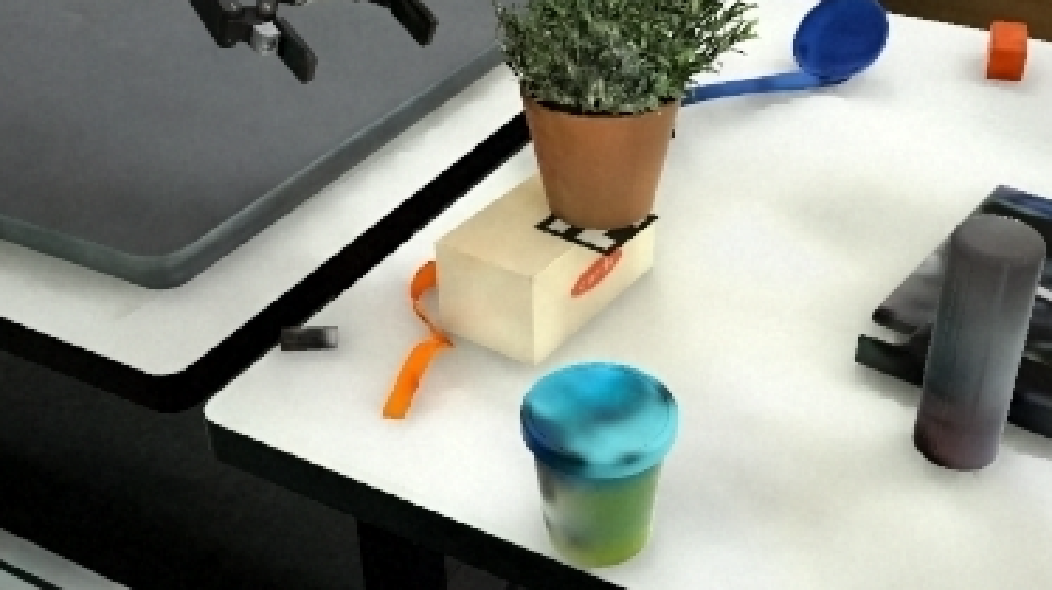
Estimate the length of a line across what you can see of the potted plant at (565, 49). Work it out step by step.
Physical span ≈ 11.8 cm
Opposite edges: (492, 3), (674, 119)
Span in the image = √((674 - 492)² + (119 - 3)²) = 216 px
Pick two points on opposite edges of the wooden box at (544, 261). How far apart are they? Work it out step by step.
Physical span ≈ 9.1 cm
Opposite edges: (494, 202), (593, 317)
Span in the image = √((593 - 494)² + (317 - 202)²) = 152 px
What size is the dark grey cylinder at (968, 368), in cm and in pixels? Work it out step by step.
Physical span ≈ 13.6 cm
Opposite edges: (945, 469), (1004, 216)
Span in the image = √((1004 - 945)² + (469 - 216)²) = 260 px
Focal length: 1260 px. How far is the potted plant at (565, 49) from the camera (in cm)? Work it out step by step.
Depth = focal length × physical span / span in the image = 1260 × 11.8 / 216 = 68.8 cm
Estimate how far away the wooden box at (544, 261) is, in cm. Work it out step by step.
Depth = focal length × physical span / span in the image = 1260 × 9.1 / 152 = 75.4 cm
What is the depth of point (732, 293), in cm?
79.0
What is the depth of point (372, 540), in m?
1.30
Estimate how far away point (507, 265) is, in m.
0.70
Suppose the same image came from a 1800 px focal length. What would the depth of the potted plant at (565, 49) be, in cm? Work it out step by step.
Depth = focal length × physical span / span in the image = 1800 × 11.8 / 216 = 98.3 cm
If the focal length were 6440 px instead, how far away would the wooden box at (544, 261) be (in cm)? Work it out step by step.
Depth = focal length × physical span / span in the image = 6440 × 9.1 / 152 = 385.6 cm
